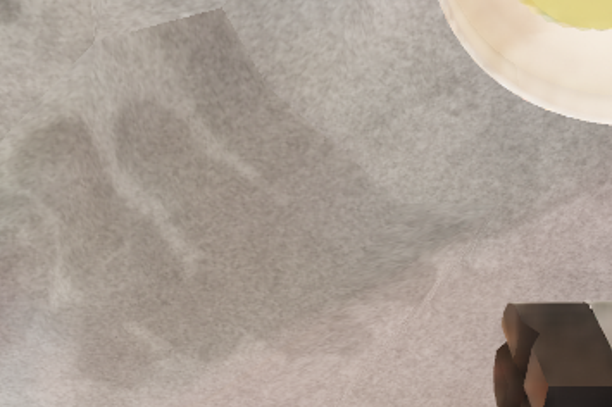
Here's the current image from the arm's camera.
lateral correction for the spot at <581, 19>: right
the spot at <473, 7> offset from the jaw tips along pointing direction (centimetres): 25.2
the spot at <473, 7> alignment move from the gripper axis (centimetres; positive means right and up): [+10.4, -7.0]
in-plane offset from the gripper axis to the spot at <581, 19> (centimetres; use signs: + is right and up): [+4.9, +3.8]
